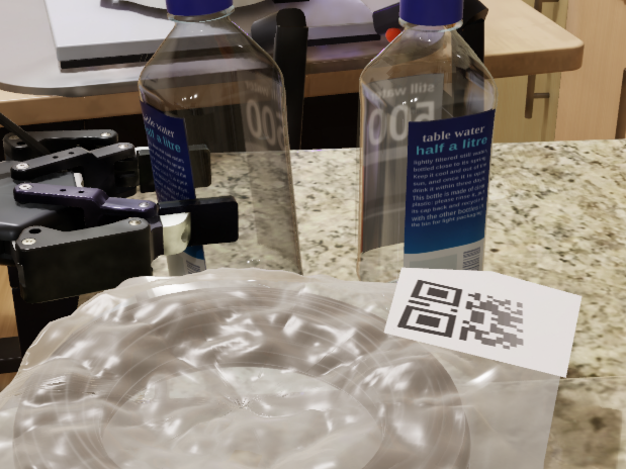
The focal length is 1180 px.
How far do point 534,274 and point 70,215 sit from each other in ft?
0.906

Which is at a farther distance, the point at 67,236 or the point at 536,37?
the point at 536,37

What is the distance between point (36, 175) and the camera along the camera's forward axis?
22.46 inches

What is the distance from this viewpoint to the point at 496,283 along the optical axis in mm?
375

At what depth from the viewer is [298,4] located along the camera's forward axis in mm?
1064

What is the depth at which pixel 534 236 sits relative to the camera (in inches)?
28.36

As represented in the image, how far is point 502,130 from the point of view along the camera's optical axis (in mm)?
2167

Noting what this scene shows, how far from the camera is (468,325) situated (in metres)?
0.351

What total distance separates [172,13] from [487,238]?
267mm

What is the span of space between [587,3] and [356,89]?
2.443 feet

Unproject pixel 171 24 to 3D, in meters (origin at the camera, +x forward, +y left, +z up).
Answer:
(1.009, 0.121, 0.180)

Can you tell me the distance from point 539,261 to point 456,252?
9.8 cm

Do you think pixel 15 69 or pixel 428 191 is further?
pixel 15 69

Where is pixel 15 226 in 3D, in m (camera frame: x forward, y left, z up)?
(0.527, 0.133, 0.003)

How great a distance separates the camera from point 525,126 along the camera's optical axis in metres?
2.000

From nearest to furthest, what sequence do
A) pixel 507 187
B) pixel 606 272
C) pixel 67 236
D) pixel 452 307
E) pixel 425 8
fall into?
pixel 452 307 → pixel 67 236 → pixel 425 8 → pixel 606 272 → pixel 507 187

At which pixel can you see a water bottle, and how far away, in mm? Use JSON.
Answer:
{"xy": [404, 202], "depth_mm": 593}

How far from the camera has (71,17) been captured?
1024 mm
